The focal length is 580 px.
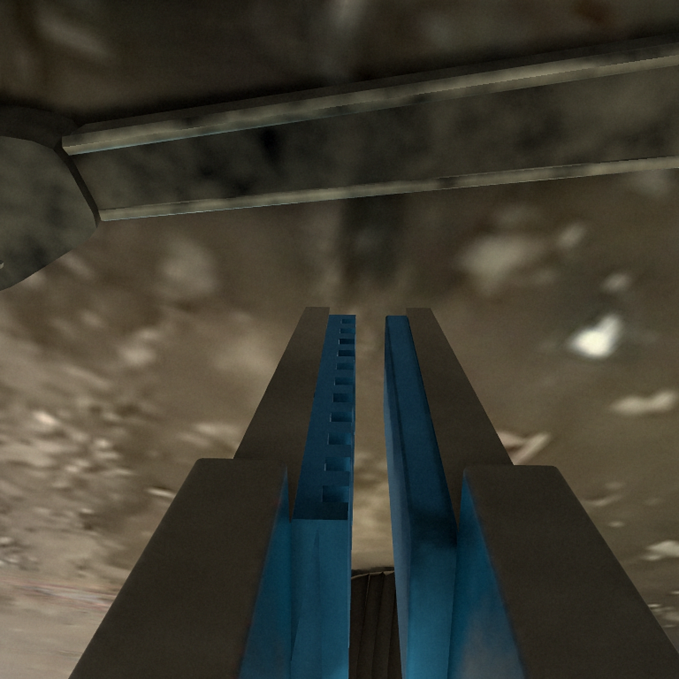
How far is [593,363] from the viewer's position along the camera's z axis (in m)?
0.118

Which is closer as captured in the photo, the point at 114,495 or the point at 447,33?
the point at 447,33

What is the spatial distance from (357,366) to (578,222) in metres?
0.051

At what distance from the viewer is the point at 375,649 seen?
180mm

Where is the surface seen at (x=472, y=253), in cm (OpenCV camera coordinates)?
(2.3, -1.5, 9.8)

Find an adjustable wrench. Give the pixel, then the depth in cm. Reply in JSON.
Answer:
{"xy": [625, 115], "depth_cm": 7.4}

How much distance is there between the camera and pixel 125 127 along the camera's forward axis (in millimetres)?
77

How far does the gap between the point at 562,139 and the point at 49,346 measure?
10.4 cm

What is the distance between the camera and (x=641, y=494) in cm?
15.7

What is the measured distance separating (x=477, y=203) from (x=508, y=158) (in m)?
0.012

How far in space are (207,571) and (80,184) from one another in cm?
7.0

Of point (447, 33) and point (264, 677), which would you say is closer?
point (264, 677)

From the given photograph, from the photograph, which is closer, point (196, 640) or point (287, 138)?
point (196, 640)

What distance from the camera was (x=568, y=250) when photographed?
0.317ft

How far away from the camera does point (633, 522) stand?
6.66 inches

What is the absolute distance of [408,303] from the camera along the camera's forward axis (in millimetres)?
107

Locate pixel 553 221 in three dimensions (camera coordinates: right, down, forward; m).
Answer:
(0.034, -0.019, 0.092)

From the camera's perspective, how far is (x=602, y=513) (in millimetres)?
166
